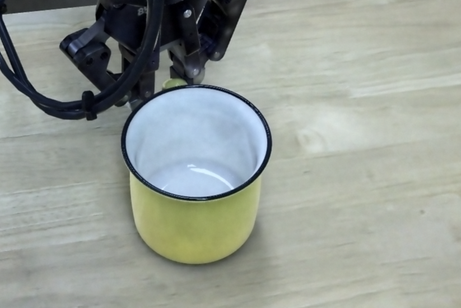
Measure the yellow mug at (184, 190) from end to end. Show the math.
Actual size ≈ 11.9 cm
Opposite edges: (168, 258), (210, 85)
Size in pixels = sqrt((210 - 168)^2 + (258 - 85)^2) = 178 px
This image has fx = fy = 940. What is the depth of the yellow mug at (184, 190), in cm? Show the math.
Depth = focal length * actual size / size in pixels = 940 * 11.9 / 178 = 62.8 cm
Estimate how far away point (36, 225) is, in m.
0.658
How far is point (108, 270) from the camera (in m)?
0.634
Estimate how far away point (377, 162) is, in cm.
69.9
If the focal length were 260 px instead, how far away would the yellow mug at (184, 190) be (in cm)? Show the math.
Depth = focal length * actual size / size in pixels = 260 * 11.9 / 178 = 17.4 cm
